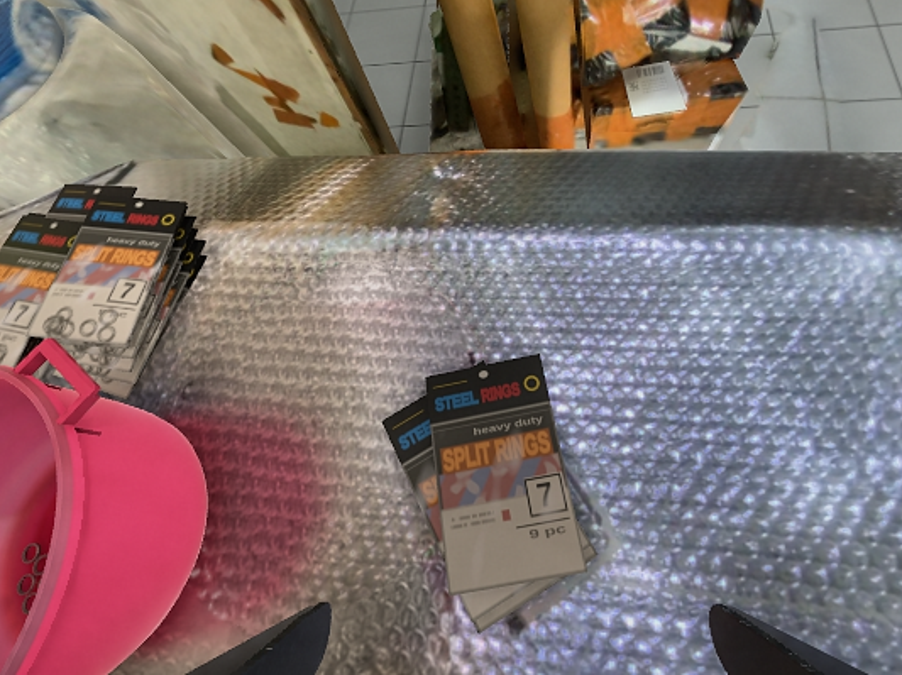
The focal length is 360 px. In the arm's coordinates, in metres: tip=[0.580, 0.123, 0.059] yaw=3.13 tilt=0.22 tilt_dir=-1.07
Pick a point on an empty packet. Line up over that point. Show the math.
Empty packet: pixel (398, 428)
Spot straight below the gripper: (539, 504)
Offset right in the picture: about -0.078 m
Offset up in the picture: about 0.038 m
Picture right, in the arm's axes = (cos(yaw), sin(yaw)) = (cos(3.13), sin(3.13)) = (-1.000, 0.012)
Picture up, in the arm's axes = (-sin(yaw), cos(yaw)) = (-0.012, -1.000)
Move = offset right * picture right + offset up * picture up = -0.078 * (-1.000, 0.012) + 0.038 * (-0.012, -1.000) = (0.078, -0.039) m
Goal = tip + move = (0.580, 0.123) + (0.078, -0.039) = (0.658, 0.084) m
Length of the move = sqrt(0.078^2 + (-0.039)^2) = 0.087 m
Lined up to begin with (within 0.02 m)? 0.087 >= 0.02, so no
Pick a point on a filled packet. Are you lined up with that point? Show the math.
Filled packet: pixel (22, 263)
Spot straight below the gripper: (539, 504)
Offset right in the picture: about -0.363 m
Offset up in the picture: about 0.156 m
Picture right, in the arm's axes = (cos(yaw), sin(yaw)) = (cos(3.13), sin(3.13)) = (-1.000, 0.012)
Picture up, in the arm's axes = (-sin(yaw), cos(yaw)) = (-0.012, -1.000)
Move = offset right * picture right + offset up * picture up = -0.363 * (-1.000, 0.012) + 0.156 * (-0.012, -1.000) = (0.361, -0.160) m
Goal = tip + move = (0.580, 0.123) + (0.361, -0.160) = (0.941, -0.037) m
Length of the move = sqrt(0.361^2 + (-0.160)^2) = 0.395 m
Lined up (within 0.02 m)? 0.395 >= 0.02, so no
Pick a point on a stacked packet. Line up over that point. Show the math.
Stacked packet: pixel (129, 239)
Spot straight below the gripper: (539, 504)
Offset right in the picture: about -0.284 m
Offset up in the picture: about 0.170 m
Picture right, in the arm's axes = (cos(yaw), sin(yaw)) = (cos(3.13), sin(3.13)) = (-1.000, 0.012)
Picture up, in the arm's axes = (-sin(yaw), cos(yaw)) = (-0.012, -1.000)
Move = offset right * picture right + offset up * picture up = -0.284 * (-1.000, 0.012) + 0.170 * (-0.012, -1.000) = (0.282, -0.173) m
Goal = tip + move = (0.580, 0.123) + (0.282, -0.173) = (0.862, -0.050) m
Length of the move = sqrt(0.282^2 + (-0.173)^2) = 0.331 m
Lined up to begin with (within 0.02 m)? 0.331 >= 0.02, so no
